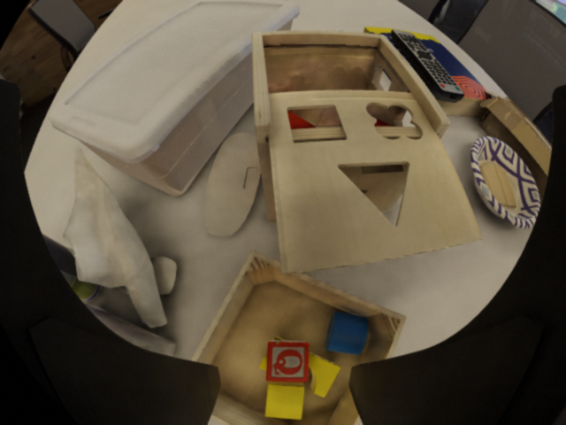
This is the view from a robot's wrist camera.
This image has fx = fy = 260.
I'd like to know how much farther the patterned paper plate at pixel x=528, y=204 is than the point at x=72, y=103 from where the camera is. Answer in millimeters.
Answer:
The patterned paper plate at pixel x=528, y=204 is 47 mm farther back.
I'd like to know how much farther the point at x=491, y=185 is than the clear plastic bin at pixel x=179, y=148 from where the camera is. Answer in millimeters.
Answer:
The point at x=491, y=185 is 53 mm farther back.
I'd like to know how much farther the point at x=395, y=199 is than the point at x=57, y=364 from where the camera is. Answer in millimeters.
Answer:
The point at x=395, y=199 is 231 mm farther back.
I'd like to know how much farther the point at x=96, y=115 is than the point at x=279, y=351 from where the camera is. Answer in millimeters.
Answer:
The point at x=96, y=115 is 25 mm farther back.
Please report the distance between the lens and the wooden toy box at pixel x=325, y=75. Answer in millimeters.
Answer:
Maybe 251 mm.
